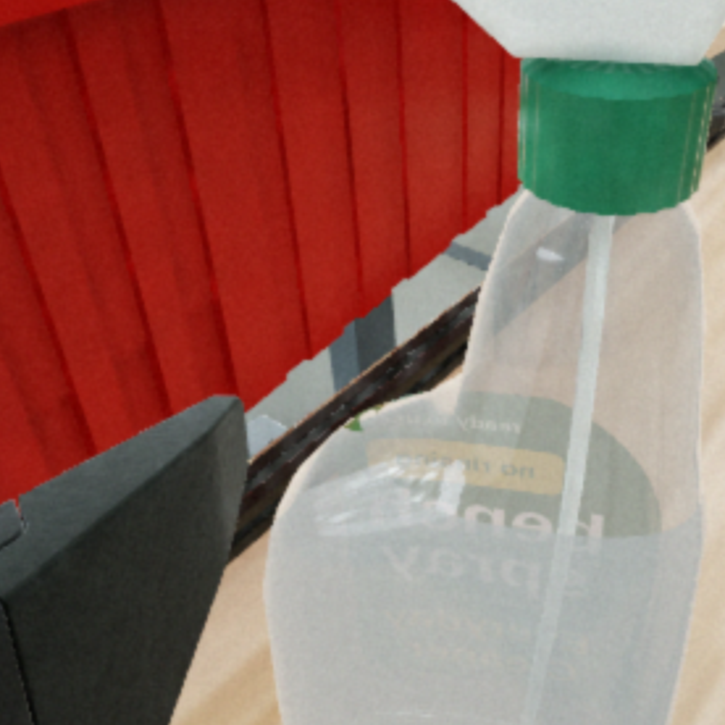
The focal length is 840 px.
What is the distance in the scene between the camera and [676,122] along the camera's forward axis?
0.120 m

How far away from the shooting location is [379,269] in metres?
0.414

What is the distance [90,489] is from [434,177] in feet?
1.198

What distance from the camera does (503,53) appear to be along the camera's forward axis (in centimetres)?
44.5

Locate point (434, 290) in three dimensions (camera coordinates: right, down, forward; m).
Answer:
(0.179, -0.178, 1.974)

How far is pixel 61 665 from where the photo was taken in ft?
0.240

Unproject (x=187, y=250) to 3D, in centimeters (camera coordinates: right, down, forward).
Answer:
(-6.1, -4.2, 31.2)

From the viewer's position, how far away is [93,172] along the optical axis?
269mm

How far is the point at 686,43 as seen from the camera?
0.375 feet

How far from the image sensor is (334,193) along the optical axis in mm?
369

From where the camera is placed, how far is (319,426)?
393 millimetres
